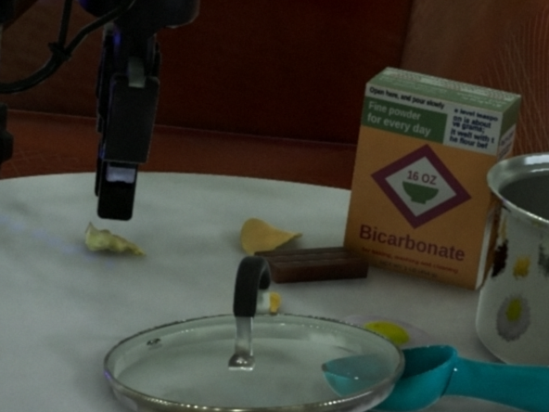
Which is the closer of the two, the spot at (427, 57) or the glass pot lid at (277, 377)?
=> the glass pot lid at (277, 377)
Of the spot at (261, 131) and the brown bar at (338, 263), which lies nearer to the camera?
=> the brown bar at (338, 263)
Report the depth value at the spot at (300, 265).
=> ~2.06 metres
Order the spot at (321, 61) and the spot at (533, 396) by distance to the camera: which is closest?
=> the spot at (533, 396)
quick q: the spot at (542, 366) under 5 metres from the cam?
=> yes
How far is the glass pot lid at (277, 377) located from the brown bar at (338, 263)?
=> ~0.29 metres
